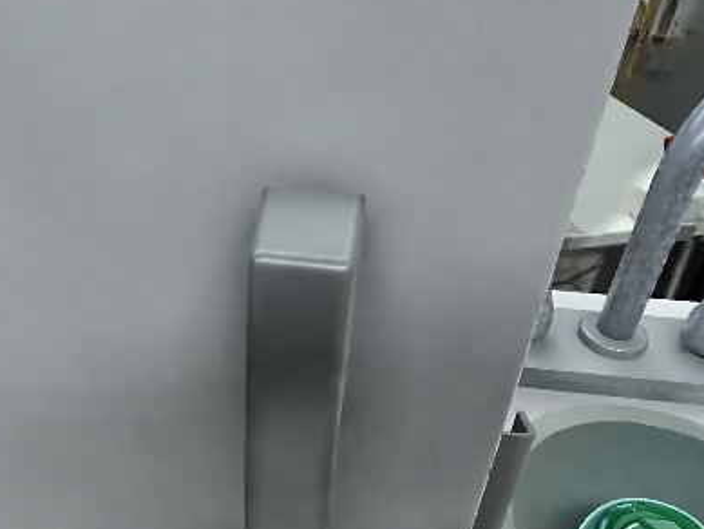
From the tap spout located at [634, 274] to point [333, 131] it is 0.31 m.
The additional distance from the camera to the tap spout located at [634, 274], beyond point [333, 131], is 0.28 m.
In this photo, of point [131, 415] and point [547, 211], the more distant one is point [131, 415].
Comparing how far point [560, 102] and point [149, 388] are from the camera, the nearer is point [560, 102].
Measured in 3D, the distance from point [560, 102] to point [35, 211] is 0.07 m.
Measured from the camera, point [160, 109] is 0.08 m away.
